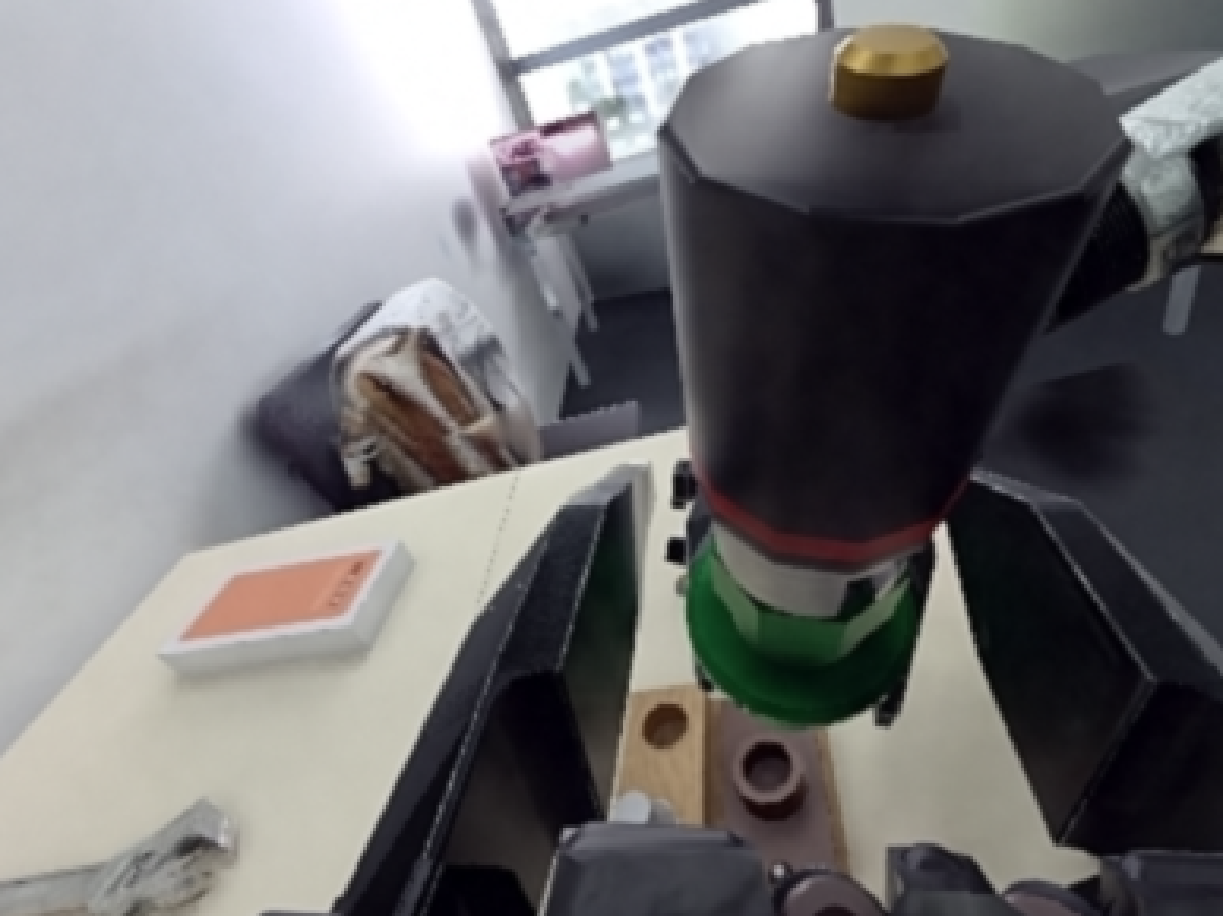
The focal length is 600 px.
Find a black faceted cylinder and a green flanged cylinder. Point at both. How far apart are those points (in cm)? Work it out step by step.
Black faceted cylinder: pixel (895, 361), depth ≈ 4.3 cm
Green flanged cylinder: pixel (848, 680), depth ≈ 10.4 cm
Offset across the image ≈ 4.8 cm
Depth offset = 10.4 − 4.3 = 6.1 cm
Distance = √(offset across the image² + depth offset²) = √(4.8² + 6.1²) = 7.8 cm
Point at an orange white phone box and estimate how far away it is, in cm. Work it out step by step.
Pixel: (327, 617)
Opposite edges: (177, 629), (400, 592)
Apparent span = √((400 − 177)² + (629 − 592)²) = 226 px
True span ≈ 18.9 cm
Depth = focal length × true span ÷ apparent span = 600 × 18.9 ÷ 226 = 50.2 cm
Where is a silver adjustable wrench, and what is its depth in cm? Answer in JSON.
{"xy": [140, 885], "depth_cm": 34.3}
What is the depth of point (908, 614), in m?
0.11
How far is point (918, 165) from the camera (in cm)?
3.9
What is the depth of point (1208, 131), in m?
0.22
